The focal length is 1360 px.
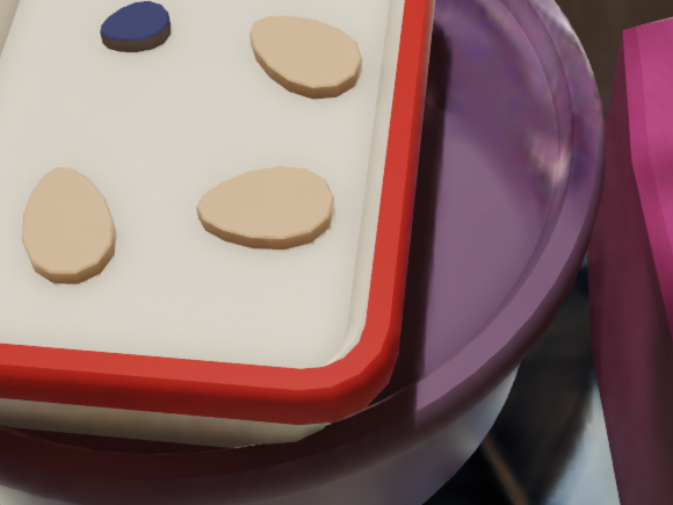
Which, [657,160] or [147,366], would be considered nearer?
[147,366]

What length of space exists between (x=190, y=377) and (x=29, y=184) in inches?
2.64

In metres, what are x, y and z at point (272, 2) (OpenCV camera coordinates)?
(-0.014, -0.053, 0.291)

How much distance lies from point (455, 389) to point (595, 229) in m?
0.10

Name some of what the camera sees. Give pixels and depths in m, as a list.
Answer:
- small blue tile [152, 21]: 0.284 m

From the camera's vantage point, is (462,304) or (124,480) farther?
(462,304)

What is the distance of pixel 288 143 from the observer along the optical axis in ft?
0.88

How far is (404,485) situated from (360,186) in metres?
0.07

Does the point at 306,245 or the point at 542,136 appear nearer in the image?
the point at 306,245

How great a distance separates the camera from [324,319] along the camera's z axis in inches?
9.62

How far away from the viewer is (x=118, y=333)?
0.24 m

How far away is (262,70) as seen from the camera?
0.918 ft

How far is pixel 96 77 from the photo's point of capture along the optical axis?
280 mm

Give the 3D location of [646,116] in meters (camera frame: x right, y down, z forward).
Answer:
(0.066, -0.029, 0.292)

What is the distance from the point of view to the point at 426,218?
289 mm

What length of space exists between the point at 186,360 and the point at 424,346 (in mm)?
65

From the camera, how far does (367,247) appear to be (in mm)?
244

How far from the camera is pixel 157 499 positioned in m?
0.25
